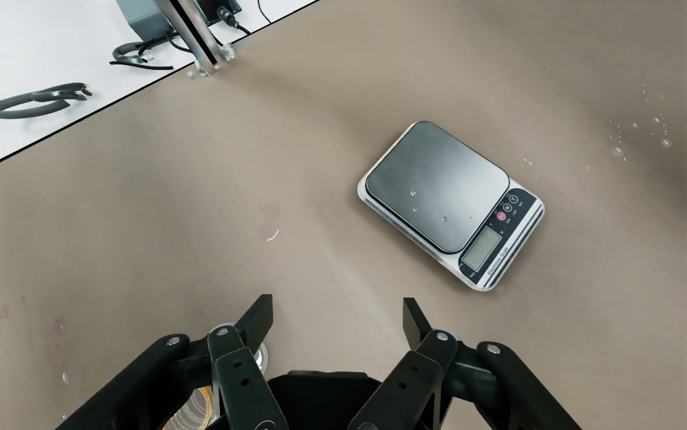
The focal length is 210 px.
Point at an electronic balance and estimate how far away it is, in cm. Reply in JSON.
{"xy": [449, 207], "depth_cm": 26.1}
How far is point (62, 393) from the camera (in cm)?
25.5
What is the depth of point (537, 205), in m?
0.271
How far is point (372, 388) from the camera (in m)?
0.073
